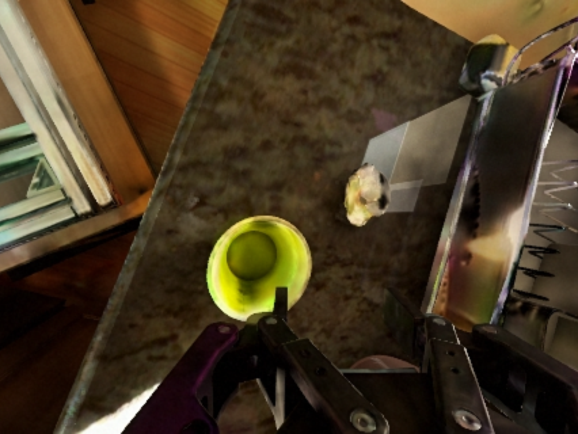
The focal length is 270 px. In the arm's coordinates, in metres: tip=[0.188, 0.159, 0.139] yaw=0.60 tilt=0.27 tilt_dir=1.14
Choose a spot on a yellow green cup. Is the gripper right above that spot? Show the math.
Yellow green cup: pixel (261, 255)
Spot straight below the gripper: (307, 279)
Error right in the picture ≈ -0.025 m
Error up in the picture ≈ 0.008 m
Picture right, in the arm's axes = (cos(yaw), sin(yaw)) = (cos(0.60), sin(0.60)) = (0.825, 0.565)
Picture up, in the arm's axes = (-sin(yaw), cos(yaw)) = (-0.565, 0.825)
Move = error right * picture right + error up * picture up = -0.025 * (0.825, 0.565) + 0.008 * (-0.565, 0.825) = (-0.025, -0.008) m
Target = tip + move = (0.188, 0.159) + (-0.025, -0.008) = (0.163, 0.151) m
Distance to move = sqrt((-0.025)^2 + (-0.008)^2) = 0.026 m
Lined up (within 0.02 m)? 0.026 >= 0.02, so no
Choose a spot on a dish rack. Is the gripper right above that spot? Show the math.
Dish rack: pixel (499, 201)
Spot straight below the gripper: (307, 279)
Error right in the picture ≈ 0.207 m
Error up in the picture ≈ 0.072 m
Picture right, in the arm's axes = (cos(yaw), sin(yaw)) = (cos(0.60), sin(0.60)) = (0.825, 0.565)
Picture up, in the arm's axes = (-sin(yaw), cos(yaw)) = (-0.565, 0.825)
Move = error right * picture right + error up * picture up = 0.207 * (0.825, 0.565) + 0.072 * (-0.565, 0.825) = (0.130, 0.176) m
Target = tip + move = (0.188, 0.159) + (0.130, 0.176) = (0.318, 0.335) m
Distance to move = sqrt(0.130^2 + 0.176^2) = 0.219 m
Lined up (within 0.02 m)? 0.219 >= 0.02, so no
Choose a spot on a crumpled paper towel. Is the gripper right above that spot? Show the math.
Crumpled paper towel: pixel (365, 189)
Spot straight below the gripper: (307, 279)
Error right in the picture ≈ 0.077 m
Error up in the picture ≈ 0.081 m
Picture right, in the arm's axes = (cos(yaw), sin(yaw)) = (cos(0.60), sin(0.60)) = (0.825, 0.565)
Picture up, in the arm's axes = (-sin(yaw), cos(yaw)) = (-0.565, 0.825)
Move = error right * picture right + error up * picture up = 0.077 * (0.825, 0.565) + 0.081 * (-0.565, 0.825) = (0.018, 0.110) m
Target = tip + move = (0.188, 0.159) + (0.018, 0.110) = (0.206, 0.269) m
Distance to move = sqrt(0.018^2 + 0.110^2) = 0.111 m
Lined up (within 0.02 m)? 0.111 >= 0.02, so no
